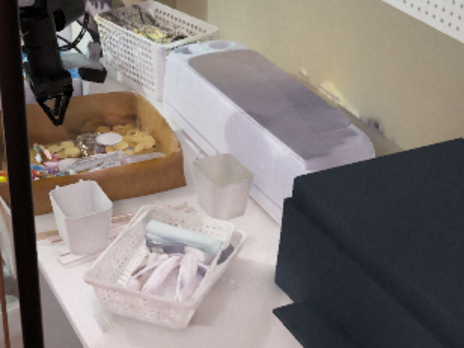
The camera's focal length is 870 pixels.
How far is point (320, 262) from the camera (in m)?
1.210
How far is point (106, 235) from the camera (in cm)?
137.2
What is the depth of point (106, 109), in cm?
172.0
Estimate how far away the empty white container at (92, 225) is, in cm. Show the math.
Physical size ≈ 11.6 cm
Edge pixels: (76, 183), (94, 251)
Size in the image = sqrt((94 - 76)^2 + (251 - 183)^2) = 70 px
Distance = focal length * physical size / size in the image = 870 * 11.6 / 70 = 144.2 cm
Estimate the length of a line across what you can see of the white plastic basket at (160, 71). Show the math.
Physical size ≈ 21.0 cm
Edge pixels: (124, 84), (167, 6)
Size in the image = sqrt((167 - 124)^2 + (84 - 6)^2) = 89 px
